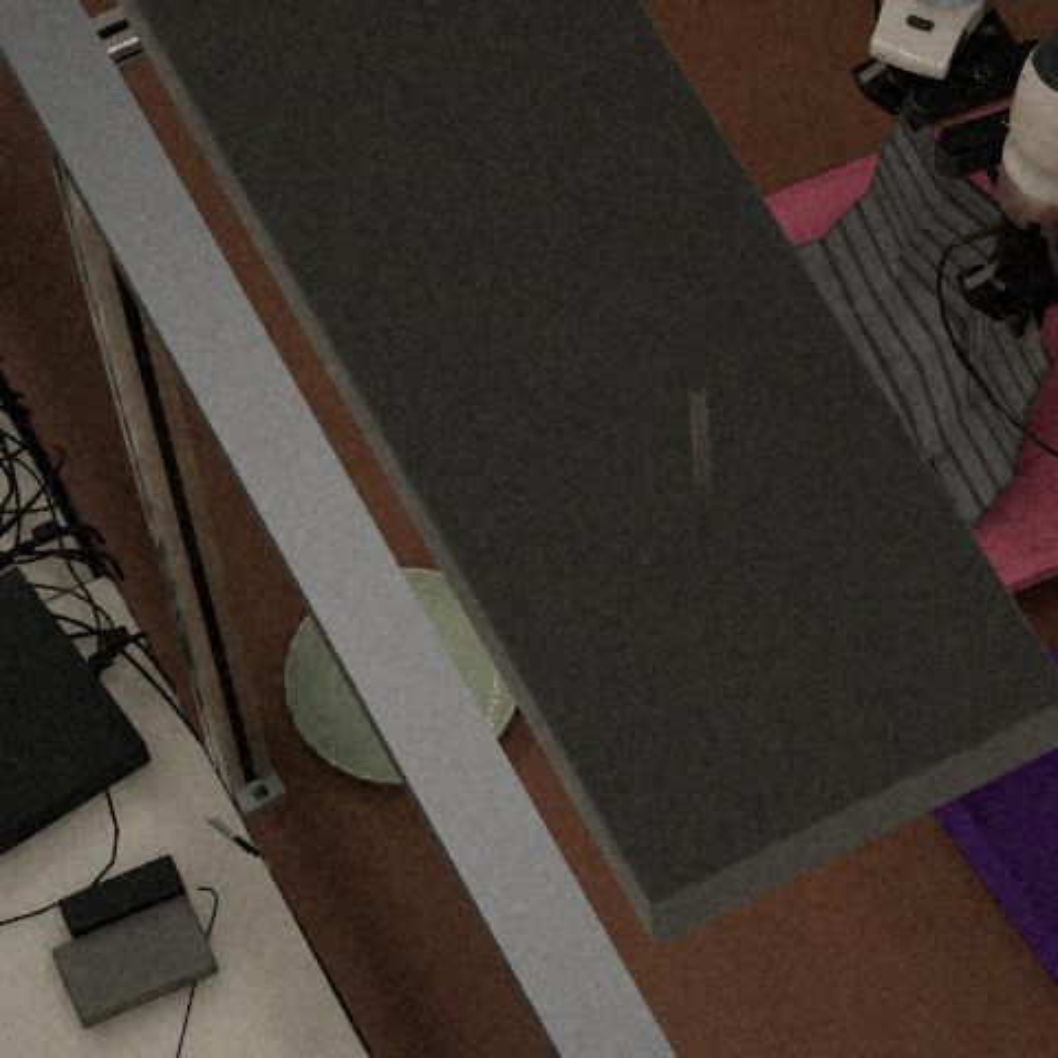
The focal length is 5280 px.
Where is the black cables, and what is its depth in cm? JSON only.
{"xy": [113, 642], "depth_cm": 440.3}
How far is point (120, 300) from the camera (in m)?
3.64
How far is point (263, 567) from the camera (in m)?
4.47
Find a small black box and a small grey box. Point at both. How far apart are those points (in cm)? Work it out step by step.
Small black box: at (78, 911), depth ≈ 430.4 cm
Small grey box: at (175, 959), depth ≈ 429.2 cm
Difference across the image ≈ 8.9 cm
Depth difference = 430.4 − 429.2 = 1.2 cm
Total distance = √(difference across the image² + depth difference²) = √(8.9² + 1.2²) = 9.0 cm
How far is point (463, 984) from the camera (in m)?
4.29
